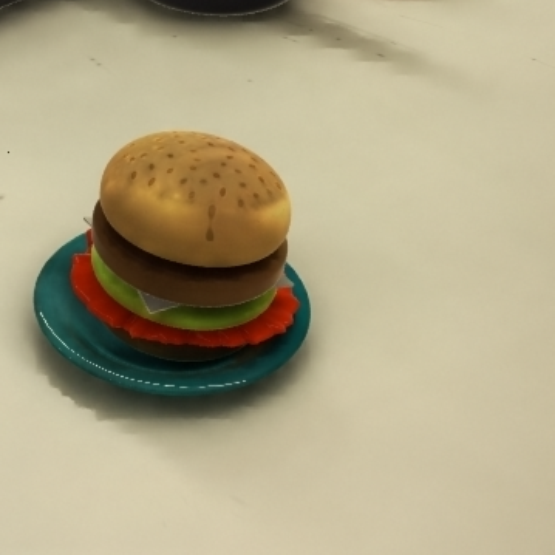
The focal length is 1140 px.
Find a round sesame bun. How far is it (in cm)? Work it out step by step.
Position in the image: (183, 195)
Edges: (102, 175), (290, 222)
Apparent span = √((290 - 102)² + (222 - 175)²) = 194 px
True span ≈ 6.4 cm
Distance = focal length · true span / apparent span = 1140 · 6.4 / 194 = 37.6 cm
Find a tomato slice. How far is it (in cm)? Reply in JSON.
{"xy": [124, 319], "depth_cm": 37.8}
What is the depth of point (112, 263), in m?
0.37
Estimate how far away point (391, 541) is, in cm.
33.8
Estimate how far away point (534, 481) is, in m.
0.36
